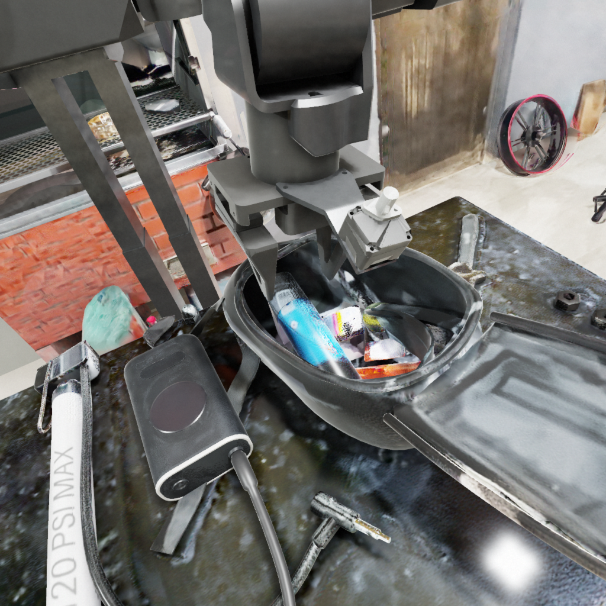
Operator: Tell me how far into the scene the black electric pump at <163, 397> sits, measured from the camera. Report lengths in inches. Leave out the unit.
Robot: 13.6
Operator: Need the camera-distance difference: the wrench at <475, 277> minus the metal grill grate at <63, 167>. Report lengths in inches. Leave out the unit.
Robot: -26.1
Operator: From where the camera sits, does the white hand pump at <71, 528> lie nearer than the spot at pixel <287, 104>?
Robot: no
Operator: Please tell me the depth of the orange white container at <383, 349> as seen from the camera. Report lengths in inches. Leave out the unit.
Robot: 13.7
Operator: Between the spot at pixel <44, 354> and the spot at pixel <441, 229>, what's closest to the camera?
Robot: spot at pixel <441, 229>
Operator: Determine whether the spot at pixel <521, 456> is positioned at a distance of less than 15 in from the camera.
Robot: yes
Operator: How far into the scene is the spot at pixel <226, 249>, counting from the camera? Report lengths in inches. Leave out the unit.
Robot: 57.4
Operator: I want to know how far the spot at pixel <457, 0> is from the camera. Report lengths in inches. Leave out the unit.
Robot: 11.9
